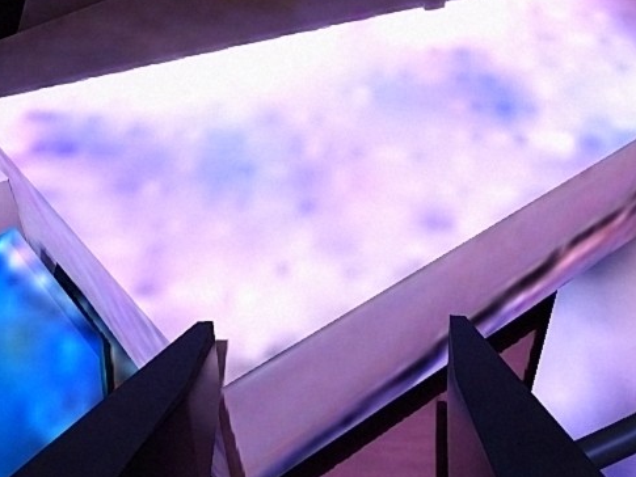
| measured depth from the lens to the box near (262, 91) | 6 inches |
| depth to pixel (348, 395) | 6 inches |
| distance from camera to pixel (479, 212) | 6 inches |
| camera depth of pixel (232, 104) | 6 inches |
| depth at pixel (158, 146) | 6 inches |
